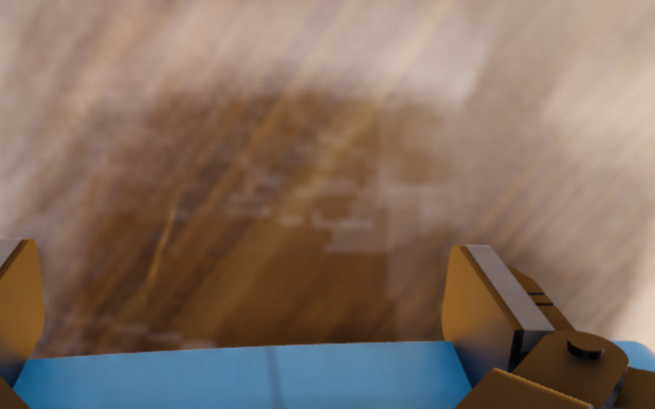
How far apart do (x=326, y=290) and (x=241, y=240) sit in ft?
0.082

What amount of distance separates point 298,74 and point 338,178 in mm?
26

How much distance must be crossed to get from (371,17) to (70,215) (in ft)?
0.271

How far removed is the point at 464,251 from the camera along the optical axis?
142 mm

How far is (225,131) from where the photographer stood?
15.8 cm

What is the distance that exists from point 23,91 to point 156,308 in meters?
0.061

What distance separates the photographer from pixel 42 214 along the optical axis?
0.162 metres

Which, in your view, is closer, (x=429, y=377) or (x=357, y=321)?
(x=429, y=377)

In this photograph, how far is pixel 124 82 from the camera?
6.01 inches

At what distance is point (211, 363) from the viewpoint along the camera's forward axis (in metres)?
0.135

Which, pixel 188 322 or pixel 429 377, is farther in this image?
pixel 188 322

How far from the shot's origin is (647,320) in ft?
0.607

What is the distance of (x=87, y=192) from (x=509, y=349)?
0.100 meters

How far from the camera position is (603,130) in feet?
0.543

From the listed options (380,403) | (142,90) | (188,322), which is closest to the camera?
(380,403)

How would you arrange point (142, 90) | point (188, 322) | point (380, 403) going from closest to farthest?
1. point (380, 403)
2. point (142, 90)
3. point (188, 322)

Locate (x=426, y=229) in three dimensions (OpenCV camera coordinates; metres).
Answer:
(0.024, 0.006, 0.171)

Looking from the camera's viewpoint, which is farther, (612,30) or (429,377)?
(612,30)

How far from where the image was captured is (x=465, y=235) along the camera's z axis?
0.172m

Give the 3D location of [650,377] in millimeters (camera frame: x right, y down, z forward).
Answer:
(49, 26, 111)

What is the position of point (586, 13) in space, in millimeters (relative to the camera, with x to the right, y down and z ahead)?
(54, -40, 155)

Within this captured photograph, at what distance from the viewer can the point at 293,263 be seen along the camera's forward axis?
0.564 feet

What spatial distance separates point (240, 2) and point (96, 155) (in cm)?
4.8
